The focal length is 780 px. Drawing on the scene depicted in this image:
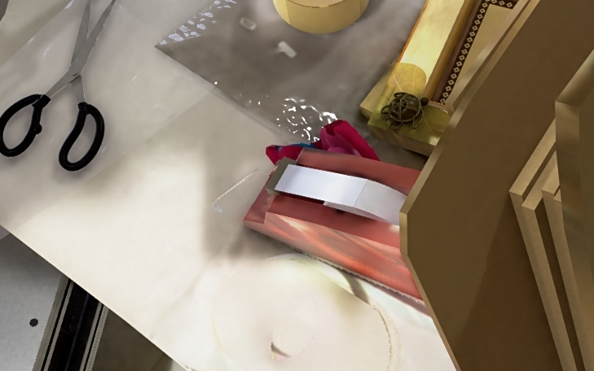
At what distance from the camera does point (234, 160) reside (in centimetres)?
71.4

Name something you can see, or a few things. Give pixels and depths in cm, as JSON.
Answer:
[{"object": "brown cardboard", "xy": [503, 127], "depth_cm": 45.6}, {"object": "black handled scissors", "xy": [85, 53], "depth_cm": 76.4}]

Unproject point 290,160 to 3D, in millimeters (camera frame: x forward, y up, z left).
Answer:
(624, 20, 5)

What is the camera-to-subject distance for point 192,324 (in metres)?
0.65

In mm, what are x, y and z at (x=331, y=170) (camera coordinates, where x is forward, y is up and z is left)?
(607, 12, -27)

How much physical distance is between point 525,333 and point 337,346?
0.490ft

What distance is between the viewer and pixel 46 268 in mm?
911

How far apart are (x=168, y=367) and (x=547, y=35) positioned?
862mm

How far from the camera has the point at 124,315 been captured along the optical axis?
0.67 metres

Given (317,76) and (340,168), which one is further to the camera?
(317,76)

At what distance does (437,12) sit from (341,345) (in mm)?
317

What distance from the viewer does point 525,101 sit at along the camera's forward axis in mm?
469

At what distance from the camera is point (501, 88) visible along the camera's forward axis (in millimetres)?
438

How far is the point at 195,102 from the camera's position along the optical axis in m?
0.74

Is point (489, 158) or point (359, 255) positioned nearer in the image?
point (489, 158)

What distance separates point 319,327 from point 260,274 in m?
0.07

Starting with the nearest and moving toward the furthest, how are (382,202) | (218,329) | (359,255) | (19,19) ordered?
1. (382,202)
2. (359,255)
3. (218,329)
4. (19,19)

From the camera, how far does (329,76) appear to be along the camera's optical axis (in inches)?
28.36
